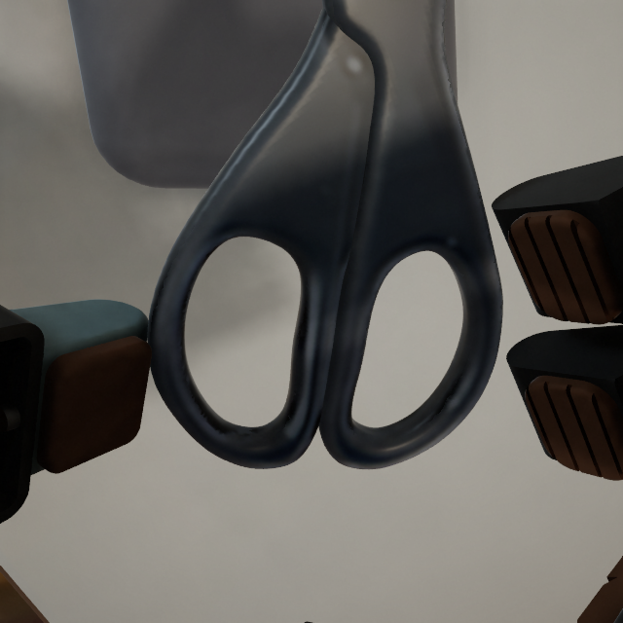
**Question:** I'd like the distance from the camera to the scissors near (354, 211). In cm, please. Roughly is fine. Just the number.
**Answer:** 11

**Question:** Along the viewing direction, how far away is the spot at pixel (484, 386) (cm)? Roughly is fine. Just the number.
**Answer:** 13

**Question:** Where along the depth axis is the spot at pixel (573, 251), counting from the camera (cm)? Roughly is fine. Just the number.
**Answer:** 10

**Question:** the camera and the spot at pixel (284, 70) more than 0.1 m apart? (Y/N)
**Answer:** Y

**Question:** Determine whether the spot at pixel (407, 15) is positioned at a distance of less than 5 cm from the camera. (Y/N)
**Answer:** N

